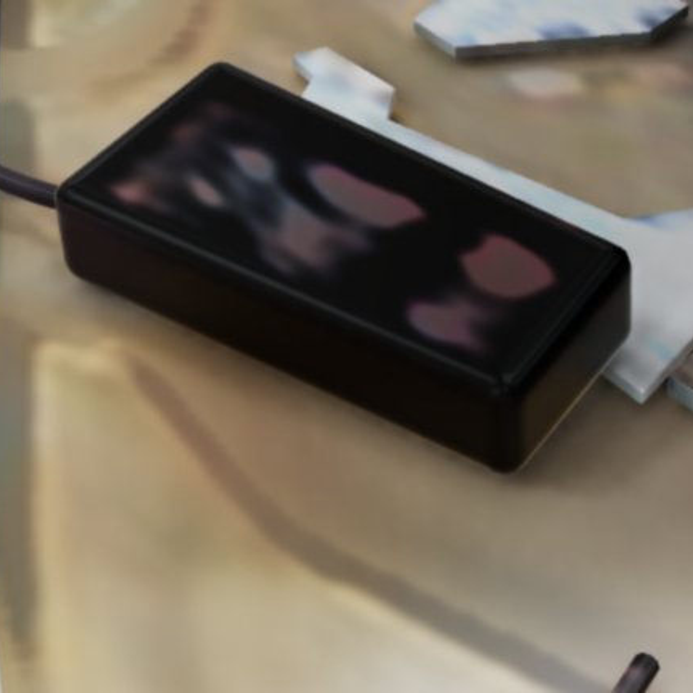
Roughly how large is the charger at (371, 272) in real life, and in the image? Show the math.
Real size ≈ 13.3 cm
Opposite edges: (104, 147), (596, 377)
Apparent size = sqrt((596 - 104)^2 + (377 - 147)^2) = 543 px
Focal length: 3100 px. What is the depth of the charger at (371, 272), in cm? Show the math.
Depth = focal length * real size / apparent size = 3100 * 13.3 / 543 = 75.9 cm
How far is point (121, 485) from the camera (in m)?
0.692
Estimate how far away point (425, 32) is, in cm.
84.9
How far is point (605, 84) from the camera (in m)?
0.835
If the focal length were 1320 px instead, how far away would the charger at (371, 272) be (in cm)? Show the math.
Depth = focal length * real size / apparent size = 1320 * 13.3 / 543 = 32.3 cm
